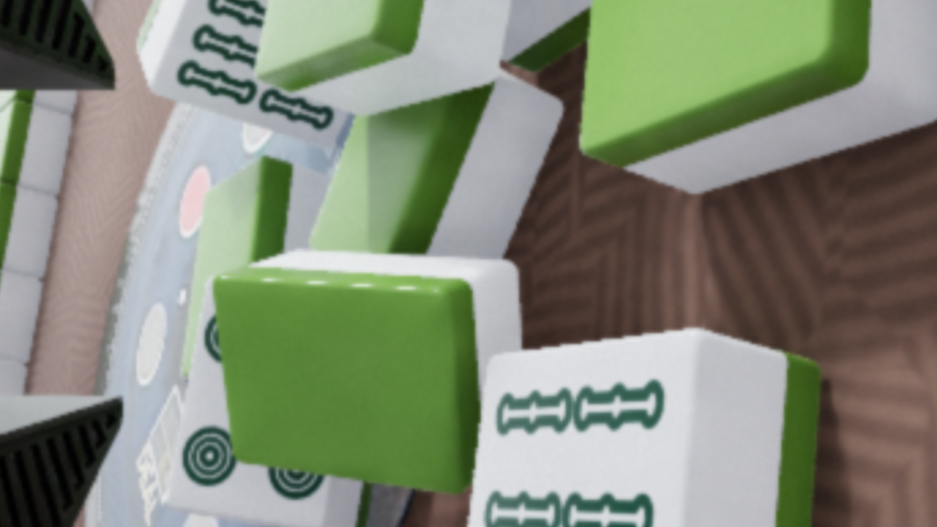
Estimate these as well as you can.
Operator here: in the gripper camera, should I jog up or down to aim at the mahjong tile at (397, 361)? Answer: down
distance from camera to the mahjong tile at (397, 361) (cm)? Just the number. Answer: 21.1
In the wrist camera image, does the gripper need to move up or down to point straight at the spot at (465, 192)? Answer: up
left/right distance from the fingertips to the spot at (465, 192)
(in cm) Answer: right 6.3
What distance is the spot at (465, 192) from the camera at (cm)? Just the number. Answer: 24.1
